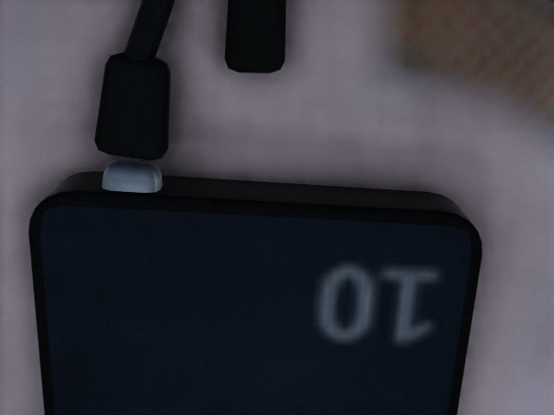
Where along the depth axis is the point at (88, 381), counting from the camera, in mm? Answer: 106
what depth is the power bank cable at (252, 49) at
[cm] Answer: 9.5
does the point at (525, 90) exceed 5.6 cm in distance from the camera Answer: Yes.
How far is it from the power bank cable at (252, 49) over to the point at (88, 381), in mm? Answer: 61
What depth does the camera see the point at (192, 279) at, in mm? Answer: 101
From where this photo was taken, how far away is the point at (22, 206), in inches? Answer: 4.3
